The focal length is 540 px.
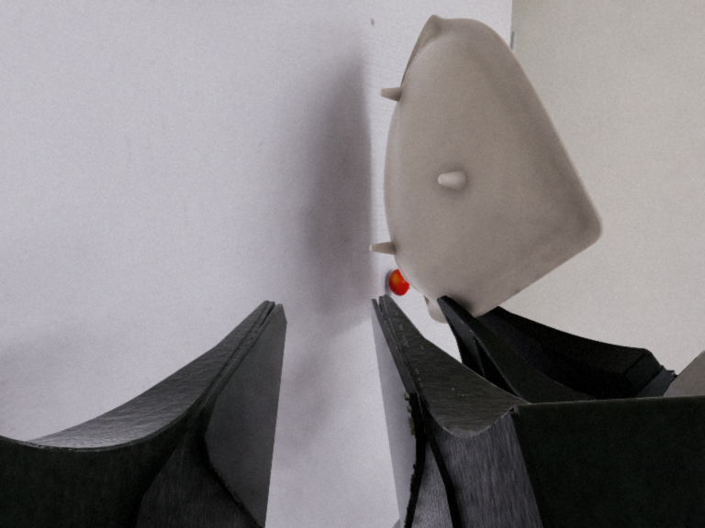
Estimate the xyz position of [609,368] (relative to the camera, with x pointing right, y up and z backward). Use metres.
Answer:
(0.124, -0.050, -0.262)

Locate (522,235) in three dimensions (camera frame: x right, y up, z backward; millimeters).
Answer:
(84, 14, -270)

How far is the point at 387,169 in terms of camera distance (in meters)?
0.381

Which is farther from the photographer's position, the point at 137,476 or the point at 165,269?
the point at 165,269

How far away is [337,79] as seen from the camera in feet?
1.297

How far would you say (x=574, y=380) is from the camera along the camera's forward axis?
0.294 metres

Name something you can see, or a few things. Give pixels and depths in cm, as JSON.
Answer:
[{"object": "triangular dish", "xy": [469, 93], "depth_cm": 29.2}]

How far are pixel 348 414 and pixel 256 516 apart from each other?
0.354 metres

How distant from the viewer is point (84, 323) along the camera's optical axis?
243 mm

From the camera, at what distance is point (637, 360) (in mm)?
255

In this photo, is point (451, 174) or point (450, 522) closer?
point (450, 522)

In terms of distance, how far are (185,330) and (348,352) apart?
182 millimetres

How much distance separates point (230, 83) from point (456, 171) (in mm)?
135

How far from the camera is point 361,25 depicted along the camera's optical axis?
0.416 metres

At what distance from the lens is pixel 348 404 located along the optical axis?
460mm

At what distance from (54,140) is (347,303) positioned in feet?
0.858

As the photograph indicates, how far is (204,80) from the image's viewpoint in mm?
288
